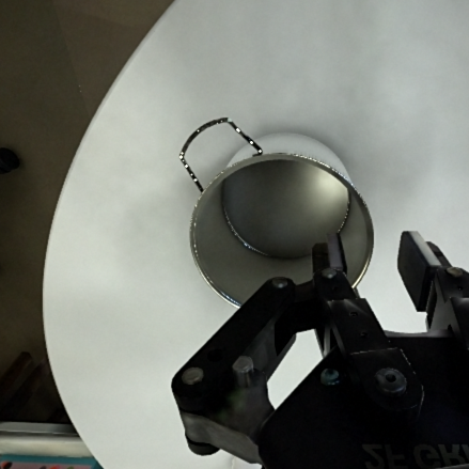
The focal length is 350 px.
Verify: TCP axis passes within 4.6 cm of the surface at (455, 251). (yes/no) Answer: no
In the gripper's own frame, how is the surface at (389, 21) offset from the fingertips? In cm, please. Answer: 1.0 cm to the right; 9.7 cm up; 7.3 cm forward
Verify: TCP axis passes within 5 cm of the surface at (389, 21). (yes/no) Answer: no
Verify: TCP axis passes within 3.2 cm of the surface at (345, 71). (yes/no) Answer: no
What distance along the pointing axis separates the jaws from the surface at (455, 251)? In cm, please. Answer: 7.4 cm
